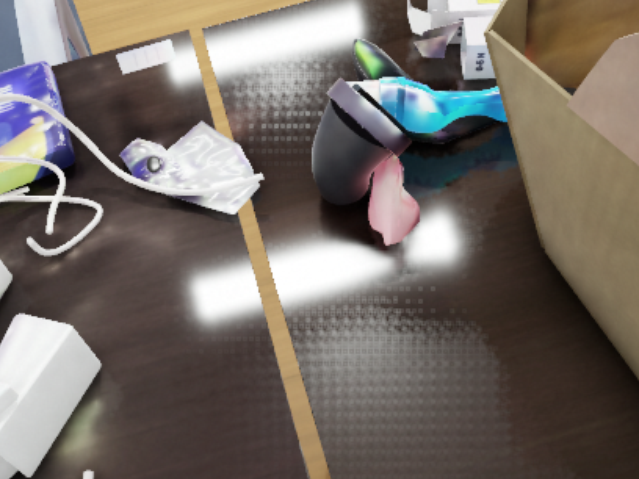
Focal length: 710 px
Question: For the log: distance between the dark rounded container at (342, 155) and the spot at (436, 85) (inches)? Just the number.
Answer: 5.6

Question: Along the viewing direction, how far away is the spot at (74, 138) (inches)? Just the number.
Answer: 19.9

Question: From where the camera is, is the dark rounded container at (342, 155) the more distant one compared to the plastic wrapper at (210, 157)? (Y/N)
Answer: N.

Question: How far is the spot at (595, 371) located from the plastic wrapper at (210, 157) (inches)? Just the number.
Answer: 10.5

Question: Estimate, in the real 3D scene, the distance from the spot at (371, 241) to the spot at (74, 138). In inches, please. Just the number.
Answer: 9.3

Question: Is the spot at (516, 439) nearer the camera than the spot at (436, 85), or is it the reverse?
Answer: spot at (516, 439)

Question: The spot at (395, 224) closer than 12 in to the lens? (Y/N)
Answer: N.

